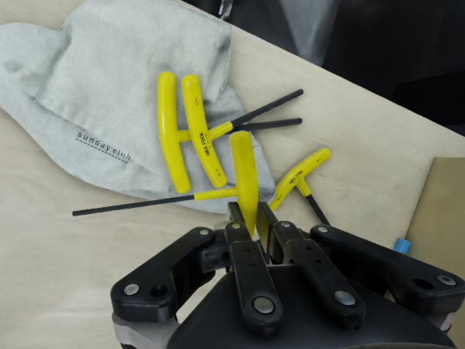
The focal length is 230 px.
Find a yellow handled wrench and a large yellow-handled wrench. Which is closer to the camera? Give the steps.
Yellow handled wrench: pixel (169, 146), depth ~ 25.6 cm
Large yellow-handled wrench: pixel (314, 160), depth ~ 34.4 cm
Comparison: 25.6 < 34.4
Answer: yellow handled wrench
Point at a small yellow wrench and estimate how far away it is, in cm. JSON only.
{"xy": [239, 152], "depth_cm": 14.5}
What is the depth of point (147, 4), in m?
0.214
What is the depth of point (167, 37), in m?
0.225
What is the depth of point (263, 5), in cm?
41.8
